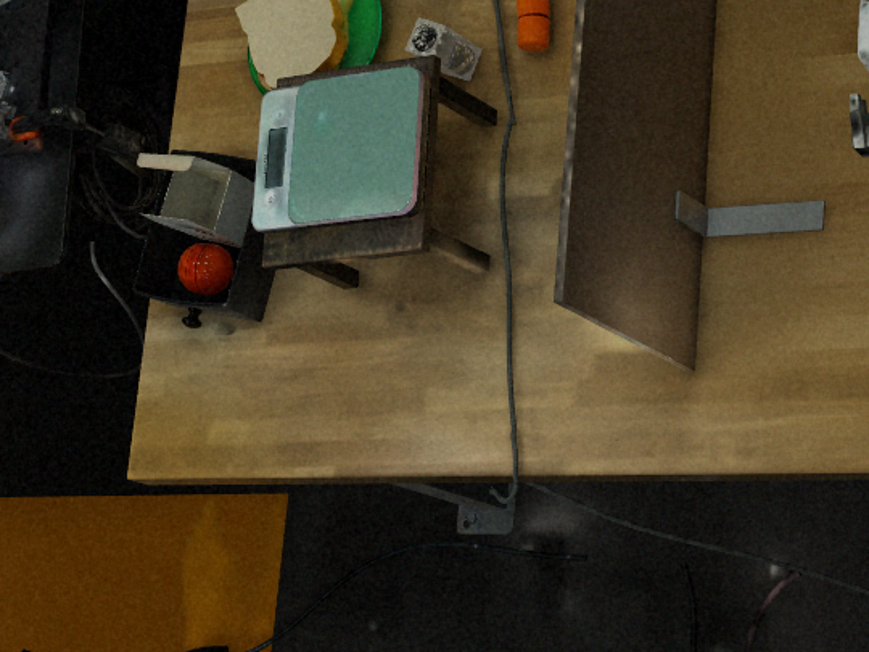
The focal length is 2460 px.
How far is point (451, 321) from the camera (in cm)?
256.1
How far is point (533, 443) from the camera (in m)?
2.474
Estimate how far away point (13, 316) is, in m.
3.807
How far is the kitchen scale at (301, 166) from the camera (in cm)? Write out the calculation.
True span ≈ 15.8 cm
Opposite edges: (332, 77), (348, 225)
Apparent span = √((348 - 332)² + (225 - 77)²) = 149 px
Distance from the camera = focal length × true span / apparent span = 2460 × 15.8 / 149 = 260.9 cm
